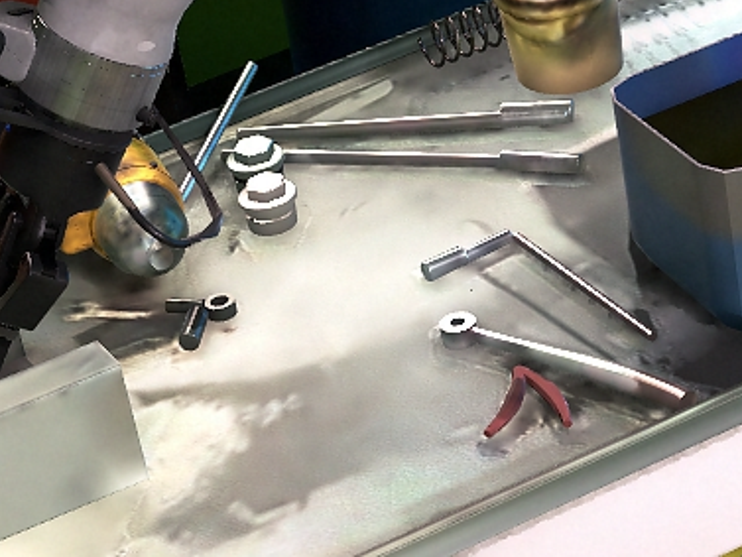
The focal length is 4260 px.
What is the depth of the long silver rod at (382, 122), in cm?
305.4
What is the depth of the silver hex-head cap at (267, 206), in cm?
290.8
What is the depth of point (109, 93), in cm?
259.9
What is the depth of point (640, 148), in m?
2.718
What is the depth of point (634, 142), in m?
2.724
